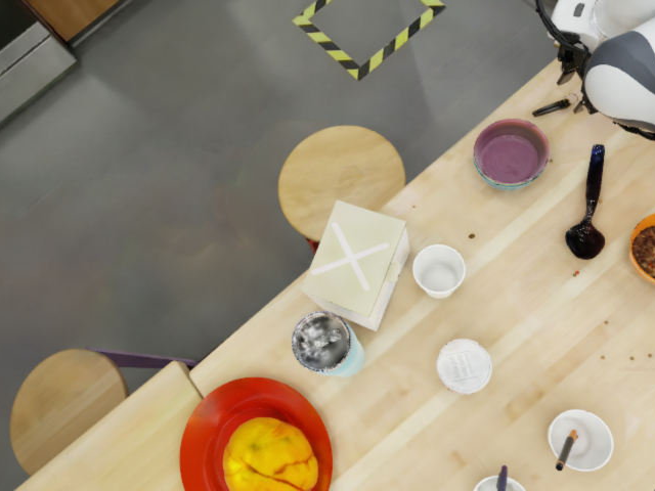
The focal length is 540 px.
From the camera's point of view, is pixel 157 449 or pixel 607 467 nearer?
pixel 607 467

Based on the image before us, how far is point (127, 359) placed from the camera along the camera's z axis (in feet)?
5.097

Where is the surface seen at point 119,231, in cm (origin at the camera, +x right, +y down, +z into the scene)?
(-87.8, -5.8, 223.8)

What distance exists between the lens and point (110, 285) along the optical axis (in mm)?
2167

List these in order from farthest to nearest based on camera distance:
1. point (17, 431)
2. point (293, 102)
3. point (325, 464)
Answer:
point (293, 102)
point (17, 431)
point (325, 464)

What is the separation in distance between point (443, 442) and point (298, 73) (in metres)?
1.819

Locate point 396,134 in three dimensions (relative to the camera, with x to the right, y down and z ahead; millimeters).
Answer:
(270, -436, 2124)

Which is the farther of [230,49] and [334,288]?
[230,49]

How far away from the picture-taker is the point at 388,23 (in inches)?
90.37

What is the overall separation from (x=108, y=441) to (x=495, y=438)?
672mm

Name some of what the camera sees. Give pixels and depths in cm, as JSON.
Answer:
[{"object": "black spoon", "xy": [584, 234], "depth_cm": 90.5}, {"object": "purple bowl", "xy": [526, 149], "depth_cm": 94.0}]

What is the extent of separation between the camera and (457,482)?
834 mm

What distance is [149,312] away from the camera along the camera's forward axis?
2095 mm

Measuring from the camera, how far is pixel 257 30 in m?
2.425

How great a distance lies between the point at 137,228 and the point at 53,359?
3.027ft

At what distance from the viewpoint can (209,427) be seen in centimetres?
92.0

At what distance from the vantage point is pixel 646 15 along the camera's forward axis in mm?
647

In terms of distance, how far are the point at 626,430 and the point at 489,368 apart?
0.230 metres
